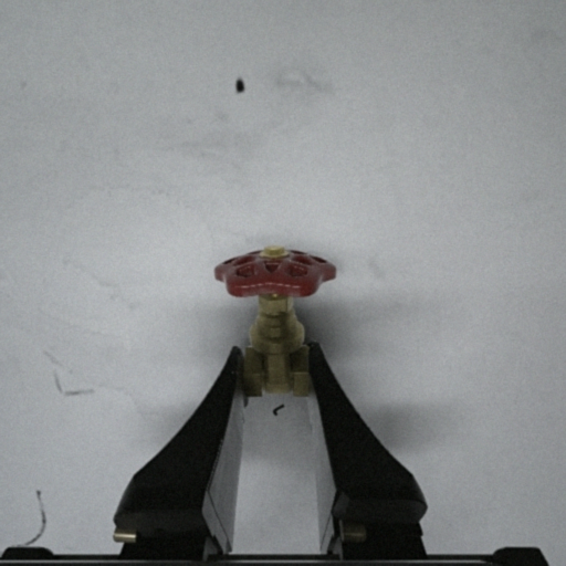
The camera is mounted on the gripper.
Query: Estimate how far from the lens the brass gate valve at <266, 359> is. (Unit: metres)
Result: About 0.122 m from the camera.
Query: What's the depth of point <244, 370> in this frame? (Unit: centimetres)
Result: 12.5 cm, roughly.
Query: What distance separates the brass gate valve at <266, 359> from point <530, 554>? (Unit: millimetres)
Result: I'd say 95 mm.
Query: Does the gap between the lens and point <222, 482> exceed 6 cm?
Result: yes
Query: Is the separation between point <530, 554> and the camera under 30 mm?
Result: no
